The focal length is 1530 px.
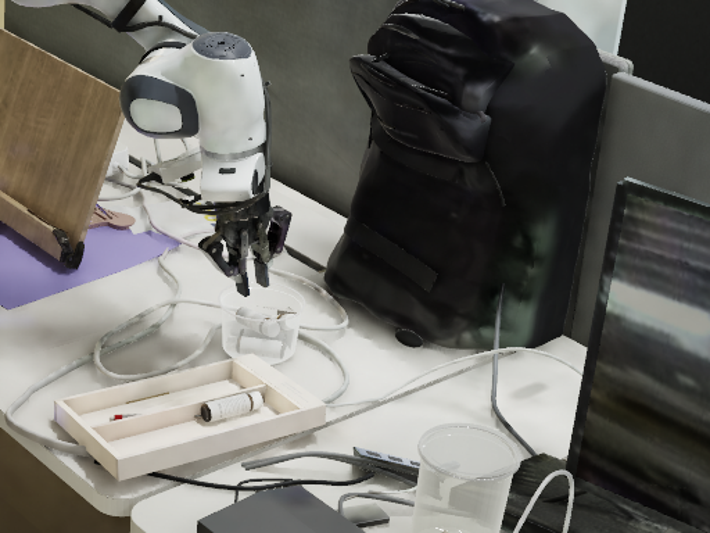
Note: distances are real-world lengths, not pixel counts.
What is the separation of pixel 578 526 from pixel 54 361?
0.726m

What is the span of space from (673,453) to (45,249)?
105.2 centimetres

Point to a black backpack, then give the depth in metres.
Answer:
(430,260), 2.119 metres

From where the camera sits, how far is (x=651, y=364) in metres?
1.590

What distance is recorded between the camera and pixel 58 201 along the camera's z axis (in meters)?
2.281

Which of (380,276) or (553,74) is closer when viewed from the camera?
(553,74)

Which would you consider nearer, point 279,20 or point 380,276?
point 380,276

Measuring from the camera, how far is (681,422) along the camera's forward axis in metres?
1.589

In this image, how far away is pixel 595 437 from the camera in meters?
1.662

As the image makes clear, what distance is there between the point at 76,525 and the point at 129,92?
1259mm

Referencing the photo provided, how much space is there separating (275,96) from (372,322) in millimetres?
591

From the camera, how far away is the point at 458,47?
202.4 cm

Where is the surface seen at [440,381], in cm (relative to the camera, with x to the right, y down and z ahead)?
(11.5, 15.5, 207.2)

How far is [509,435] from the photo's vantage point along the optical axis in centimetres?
195.1

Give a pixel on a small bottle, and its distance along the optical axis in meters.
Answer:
[243, 405], 1.898 meters

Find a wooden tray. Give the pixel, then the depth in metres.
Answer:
(176, 426), 1.875 metres

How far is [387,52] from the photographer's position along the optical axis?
6.934 ft

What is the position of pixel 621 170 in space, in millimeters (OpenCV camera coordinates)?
(361, -130, 2071)

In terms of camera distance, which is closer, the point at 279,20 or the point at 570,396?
the point at 570,396

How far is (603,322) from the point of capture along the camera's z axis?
1.610 meters
